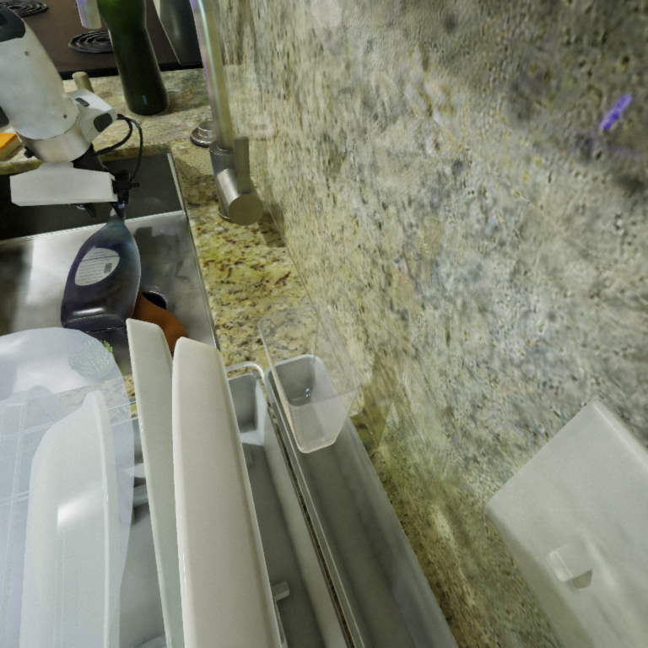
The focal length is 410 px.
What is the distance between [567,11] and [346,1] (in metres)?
0.171

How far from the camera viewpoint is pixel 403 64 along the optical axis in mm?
203

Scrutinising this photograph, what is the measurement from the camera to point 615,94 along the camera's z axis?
112mm

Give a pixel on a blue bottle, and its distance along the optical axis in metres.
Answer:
(115, 255), 0.706 metres

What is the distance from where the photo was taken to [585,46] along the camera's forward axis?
0.382 ft

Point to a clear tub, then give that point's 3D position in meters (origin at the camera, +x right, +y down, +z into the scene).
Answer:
[328,369], at (0.004, 0.036, 0.323)

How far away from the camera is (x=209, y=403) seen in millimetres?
106

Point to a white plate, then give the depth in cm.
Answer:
(204,529), 7.7 cm

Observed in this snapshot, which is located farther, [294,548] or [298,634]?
[294,548]

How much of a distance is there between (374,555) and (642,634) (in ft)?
0.590

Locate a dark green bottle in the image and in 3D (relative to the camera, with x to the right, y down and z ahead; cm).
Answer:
(123,32), at (-36.2, -52.7, 74.7)

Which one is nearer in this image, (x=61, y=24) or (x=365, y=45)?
(x=365, y=45)

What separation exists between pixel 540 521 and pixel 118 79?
118.6cm

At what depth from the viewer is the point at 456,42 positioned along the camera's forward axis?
0.540 feet

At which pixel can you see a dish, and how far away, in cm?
(67,472), 18.4 cm

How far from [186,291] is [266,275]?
26.0 cm

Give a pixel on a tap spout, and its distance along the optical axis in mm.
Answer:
[210, 29], 456 mm

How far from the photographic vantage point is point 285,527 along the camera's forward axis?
33.3cm

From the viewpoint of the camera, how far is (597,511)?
14.5 cm

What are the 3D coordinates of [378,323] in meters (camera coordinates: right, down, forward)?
(0.043, 0.000, 0.323)

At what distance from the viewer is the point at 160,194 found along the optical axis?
0.854 meters

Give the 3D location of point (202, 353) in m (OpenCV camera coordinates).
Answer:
(-0.040, 0.010, 0.136)

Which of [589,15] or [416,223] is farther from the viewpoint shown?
[416,223]
